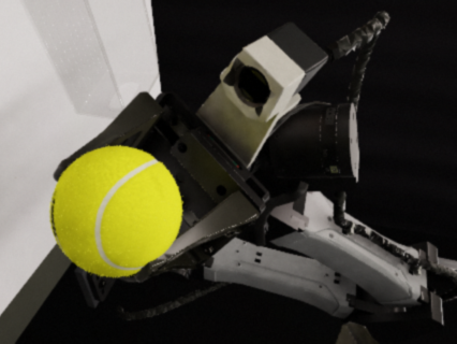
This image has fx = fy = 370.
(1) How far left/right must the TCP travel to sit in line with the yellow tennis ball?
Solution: Left 1.1 inches.
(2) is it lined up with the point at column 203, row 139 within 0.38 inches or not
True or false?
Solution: False.
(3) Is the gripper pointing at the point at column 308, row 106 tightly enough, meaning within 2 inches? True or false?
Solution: False.
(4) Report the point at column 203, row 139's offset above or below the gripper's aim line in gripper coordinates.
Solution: Down 0.6 inches.
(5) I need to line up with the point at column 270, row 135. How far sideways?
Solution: Right 2.8 inches.
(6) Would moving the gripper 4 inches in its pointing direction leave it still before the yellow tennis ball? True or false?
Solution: False.
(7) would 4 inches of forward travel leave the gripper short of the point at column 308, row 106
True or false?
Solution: True.
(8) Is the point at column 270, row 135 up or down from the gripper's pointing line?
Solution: Down.
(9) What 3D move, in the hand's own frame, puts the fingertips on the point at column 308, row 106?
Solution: Right 4.1 inches, down 0.8 inches and forward 8.6 inches.
